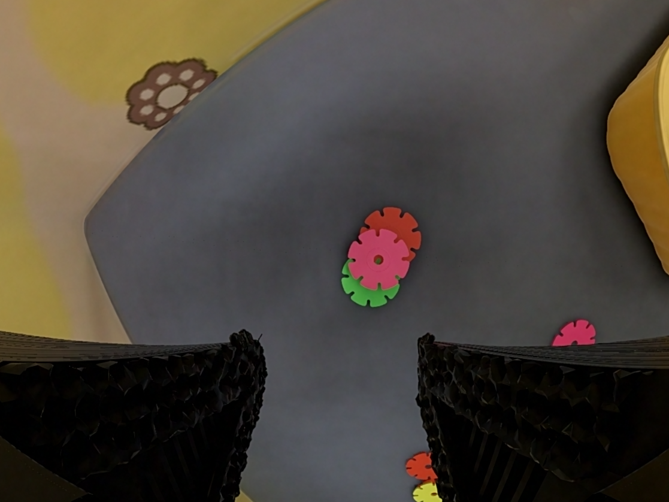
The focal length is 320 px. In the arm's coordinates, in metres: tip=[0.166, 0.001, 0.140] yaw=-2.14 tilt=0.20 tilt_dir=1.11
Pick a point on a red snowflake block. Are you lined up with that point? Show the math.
Red snowflake block: pixel (413, 241)
Spot straight below the gripper: (374, 281)
Error right in the image ≈ 0.020 m
Error up in the image ≈ 0.021 m
Image right, in the arm's axes = (cos(yaw), sin(yaw)) = (cos(-2.14), sin(-2.14)) = (-0.539, -0.842)
Image up, in the arm's axes = (-sin(yaw), cos(yaw)) = (0.842, -0.539)
Move = error right × image right + error up × image up = 0.020 × (-0.539, -0.842) + 0.021 × (0.842, -0.539) = (0.007, -0.028) m
Goal = tip + move = (0.166, 0.001) + (0.007, -0.028) = (0.173, -0.027) m
Length of the move = √(0.007² + (-0.028)²) = 0.029 m
Lined up (within 0.02 m)? 0.029 ≥ 0.02, so no
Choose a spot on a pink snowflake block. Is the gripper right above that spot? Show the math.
Pink snowflake block: pixel (390, 249)
Spot straight below the gripper: (374, 281)
Error right in the image ≈ 0.008 m
Error up in the image ≈ 0.017 m
Image right, in the arm's axes = (cos(yaw), sin(yaw)) = (cos(-2.14), sin(-2.14)) = (-0.539, -0.842)
Image up, in the arm's axes = (-sin(yaw), cos(yaw)) = (0.842, -0.539)
Move = error right × image right + error up × image up = 0.008 × (-0.539, -0.842) + 0.017 × (0.842, -0.539) = (0.010, -0.016) m
Goal = tip + move = (0.166, 0.001) + (0.010, -0.016) = (0.176, -0.015) m
Length of the move = √(0.010² + (-0.016)²) = 0.019 m
Lined up (within 0.02 m)? 0.019 < 0.02, so yes
